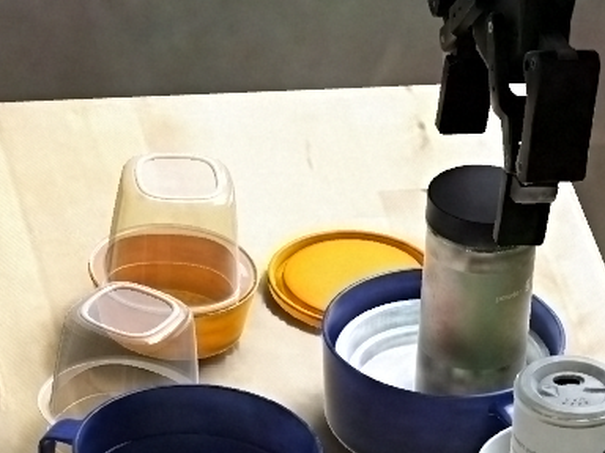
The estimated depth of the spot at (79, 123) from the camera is 3.6m.
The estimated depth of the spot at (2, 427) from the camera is 3.3m.
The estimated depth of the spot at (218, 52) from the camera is 3.8m.
